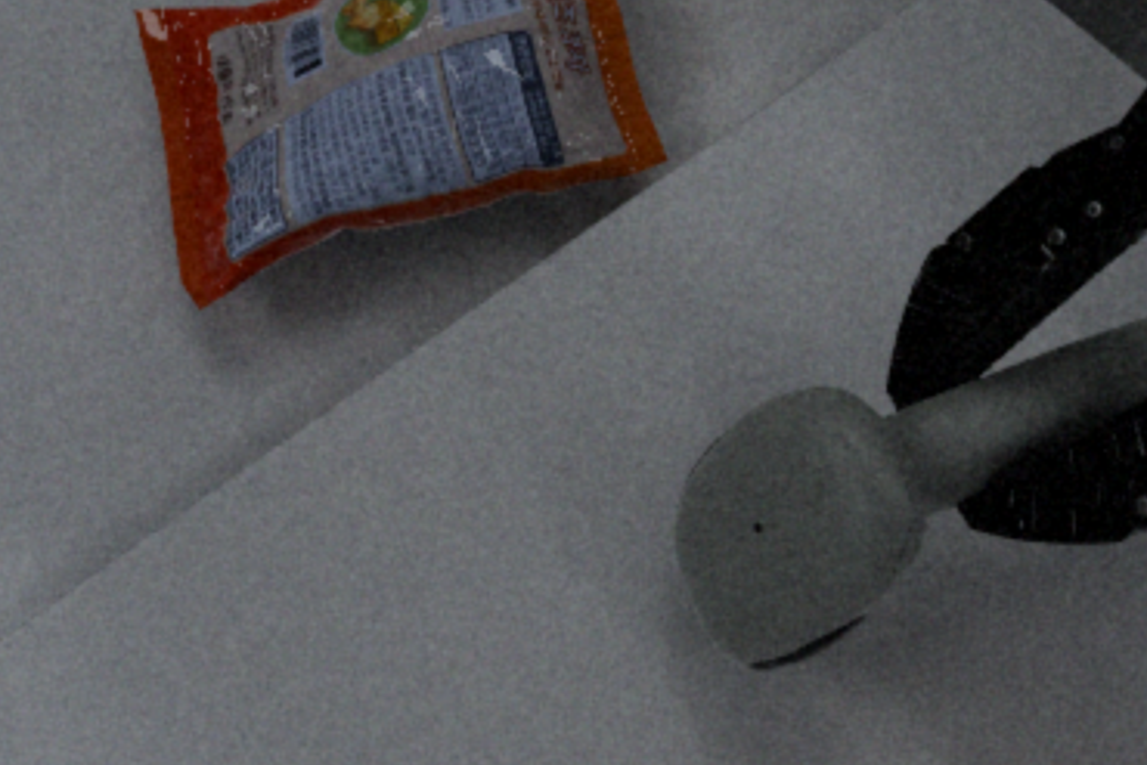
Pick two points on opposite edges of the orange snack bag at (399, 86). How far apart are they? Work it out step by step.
Physical size ~ 22.3 cm
Opposite edges: (167, 159), (622, 17)
Size in pixels = sqrt((622 - 167)**2 + (159 - 17)**2) = 477 px
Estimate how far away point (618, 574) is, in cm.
36.5
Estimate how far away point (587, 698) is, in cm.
35.3
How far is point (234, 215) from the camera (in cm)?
43.2
